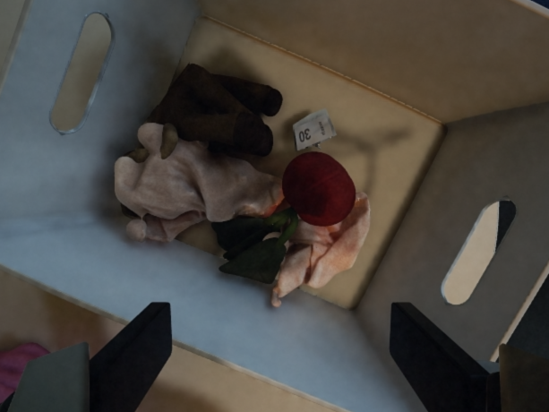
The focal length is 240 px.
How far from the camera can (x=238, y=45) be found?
29.6 cm

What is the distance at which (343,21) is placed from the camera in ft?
0.691

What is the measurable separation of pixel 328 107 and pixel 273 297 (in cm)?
23.4

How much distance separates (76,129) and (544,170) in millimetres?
382

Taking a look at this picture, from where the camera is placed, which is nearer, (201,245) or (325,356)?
(325,356)

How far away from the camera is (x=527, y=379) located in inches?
1.67

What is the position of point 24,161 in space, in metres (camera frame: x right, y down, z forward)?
(-0.191, -0.034, 0.188)

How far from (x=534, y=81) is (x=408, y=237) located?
17.5 centimetres

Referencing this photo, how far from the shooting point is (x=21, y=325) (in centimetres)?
34.9

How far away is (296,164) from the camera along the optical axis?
226 millimetres

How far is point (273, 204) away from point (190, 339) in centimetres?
15.3

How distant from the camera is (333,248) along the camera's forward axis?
0.852 ft

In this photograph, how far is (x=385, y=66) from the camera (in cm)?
24.5

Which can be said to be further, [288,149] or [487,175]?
[288,149]

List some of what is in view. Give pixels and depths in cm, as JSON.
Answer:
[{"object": "brown plush toy", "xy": [181, 118], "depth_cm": 23.9}]

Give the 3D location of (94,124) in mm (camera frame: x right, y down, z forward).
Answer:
(-168, -77, 228)

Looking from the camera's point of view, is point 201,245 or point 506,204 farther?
point 506,204

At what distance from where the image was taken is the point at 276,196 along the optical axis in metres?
0.276
